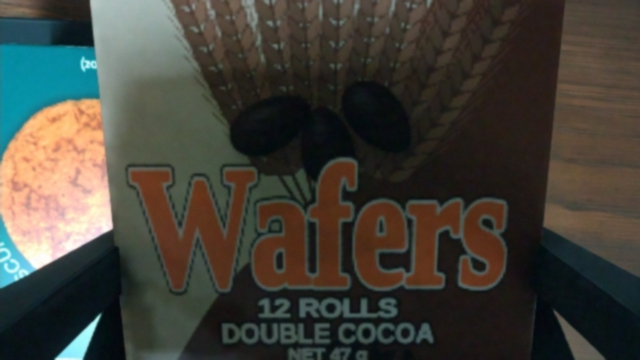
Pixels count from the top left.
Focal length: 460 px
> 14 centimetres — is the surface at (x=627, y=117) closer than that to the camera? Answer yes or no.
No.
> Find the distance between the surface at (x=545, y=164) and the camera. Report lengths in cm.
7.5 centimetres.
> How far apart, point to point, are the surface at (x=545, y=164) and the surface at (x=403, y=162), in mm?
23 millimetres.
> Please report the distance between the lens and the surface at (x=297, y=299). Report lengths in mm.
80 millimetres.
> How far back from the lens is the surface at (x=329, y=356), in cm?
8.2 centimetres.
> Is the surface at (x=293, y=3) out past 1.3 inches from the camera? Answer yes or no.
Yes.
